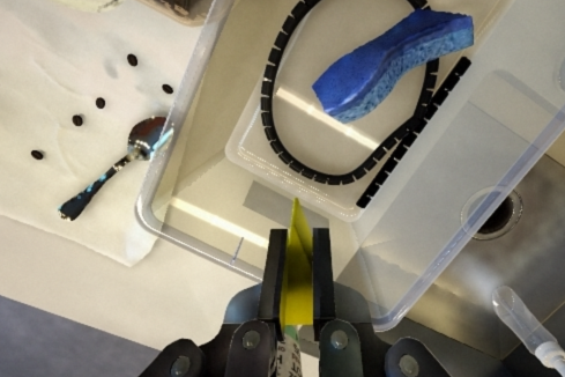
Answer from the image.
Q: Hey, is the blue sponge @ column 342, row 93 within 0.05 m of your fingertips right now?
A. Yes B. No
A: B
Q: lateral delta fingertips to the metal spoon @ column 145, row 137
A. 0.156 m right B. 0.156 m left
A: B
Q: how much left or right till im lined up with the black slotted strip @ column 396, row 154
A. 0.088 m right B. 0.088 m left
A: A
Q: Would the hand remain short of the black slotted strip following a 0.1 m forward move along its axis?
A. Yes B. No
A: A
